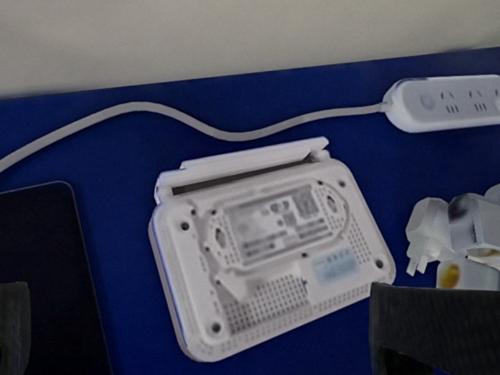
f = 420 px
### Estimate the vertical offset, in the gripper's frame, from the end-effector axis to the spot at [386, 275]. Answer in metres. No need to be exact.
down: 0.09 m

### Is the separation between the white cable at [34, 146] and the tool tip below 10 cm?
no

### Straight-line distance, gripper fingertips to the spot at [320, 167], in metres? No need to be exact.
0.30 m

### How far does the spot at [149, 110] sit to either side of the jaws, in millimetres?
left: 67 mm

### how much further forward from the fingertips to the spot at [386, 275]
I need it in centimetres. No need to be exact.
26 cm

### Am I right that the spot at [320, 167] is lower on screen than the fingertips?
no

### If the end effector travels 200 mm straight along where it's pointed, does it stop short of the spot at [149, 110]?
yes

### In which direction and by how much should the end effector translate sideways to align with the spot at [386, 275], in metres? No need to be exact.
right: 0.13 m

